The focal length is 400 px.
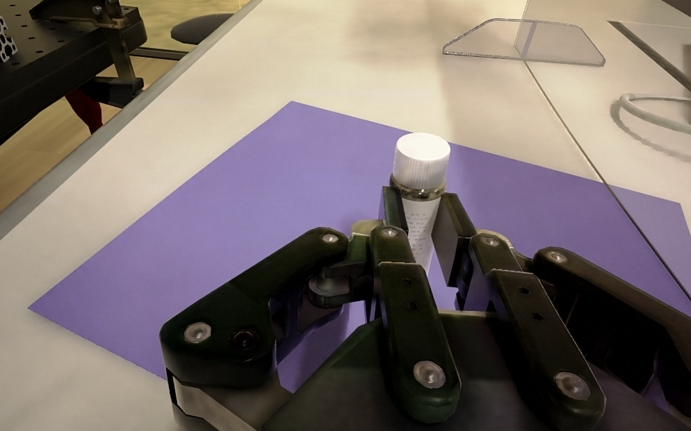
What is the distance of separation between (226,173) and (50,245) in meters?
0.11

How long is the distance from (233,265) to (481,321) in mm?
162

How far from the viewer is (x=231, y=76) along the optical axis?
0.42m

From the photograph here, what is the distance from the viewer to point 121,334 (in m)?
0.19

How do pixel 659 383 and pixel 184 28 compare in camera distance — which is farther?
pixel 184 28

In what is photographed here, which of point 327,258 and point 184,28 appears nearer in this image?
point 327,258

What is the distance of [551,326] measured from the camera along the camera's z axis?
0.278 ft

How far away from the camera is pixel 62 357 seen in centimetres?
18.4

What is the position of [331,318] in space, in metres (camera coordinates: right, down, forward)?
(-0.004, 0.032, 0.124)

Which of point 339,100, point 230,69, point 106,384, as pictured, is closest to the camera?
point 106,384

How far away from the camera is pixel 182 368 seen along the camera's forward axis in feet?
0.26

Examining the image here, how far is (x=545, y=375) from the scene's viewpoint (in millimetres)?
73

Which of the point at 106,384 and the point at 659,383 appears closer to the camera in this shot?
the point at 659,383

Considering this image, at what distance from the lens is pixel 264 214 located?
0.26 metres

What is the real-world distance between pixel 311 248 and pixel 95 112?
510mm

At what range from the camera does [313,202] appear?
27.1 centimetres

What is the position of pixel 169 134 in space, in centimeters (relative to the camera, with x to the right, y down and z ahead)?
(-14.4, -6.6, 32.8)

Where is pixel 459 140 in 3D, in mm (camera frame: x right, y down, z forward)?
(99, -65, 347)

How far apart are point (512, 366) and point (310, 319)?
0.190ft

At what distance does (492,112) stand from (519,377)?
13.95 inches

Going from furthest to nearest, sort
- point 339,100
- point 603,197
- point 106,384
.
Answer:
1. point 339,100
2. point 603,197
3. point 106,384

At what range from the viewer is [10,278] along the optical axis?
21.4 cm

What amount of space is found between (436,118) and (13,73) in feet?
1.20
